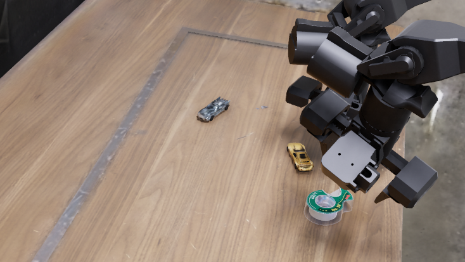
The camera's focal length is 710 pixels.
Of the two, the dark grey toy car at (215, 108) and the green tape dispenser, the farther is the dark grey toy car.
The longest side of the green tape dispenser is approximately 0.078 m.
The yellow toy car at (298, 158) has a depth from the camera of 1.141 m.
